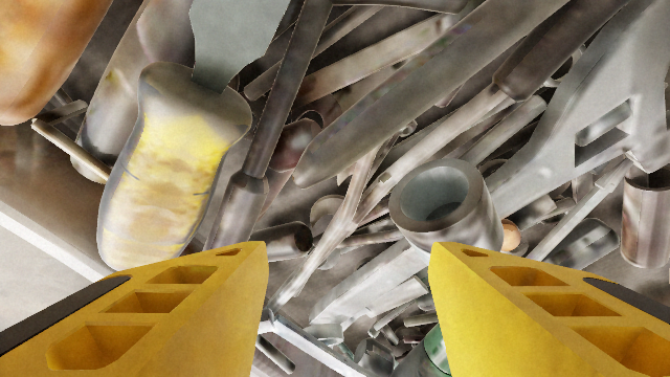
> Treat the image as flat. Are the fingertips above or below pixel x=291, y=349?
The fingertips appear above pixel x=291, y=349 in the image.
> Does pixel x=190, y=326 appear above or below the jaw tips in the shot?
Pixel x=190, y=326 appears below the jaw tips in the shot.
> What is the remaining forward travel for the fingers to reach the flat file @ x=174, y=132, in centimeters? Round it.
Looking down the gripper's axis, the fingertips are behind the flat file @ x=174, y=132 by 1 cm.
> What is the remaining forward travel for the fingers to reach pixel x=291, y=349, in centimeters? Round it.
Looking down the gripper's axis, the fingertips are behind pixel x=291, y=349 by 6 cm.
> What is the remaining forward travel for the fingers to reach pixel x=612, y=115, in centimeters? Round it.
Looking down the gripper's axis, the fingertips are behind pixel x=612, y=115 by 5 cm.
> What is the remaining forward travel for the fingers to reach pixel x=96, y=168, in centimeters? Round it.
Looking down the gripper's axis, the fingertips are behind pixel x=96, y=168 by 3 cm.
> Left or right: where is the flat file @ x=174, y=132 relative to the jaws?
From the hand's current position, the flat file @ x=174, y=132 is to the left.
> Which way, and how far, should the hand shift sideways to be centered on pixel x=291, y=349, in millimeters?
The left/right gap between the gripper fingers and pixel x=291, y=349 measures 33 mm left.
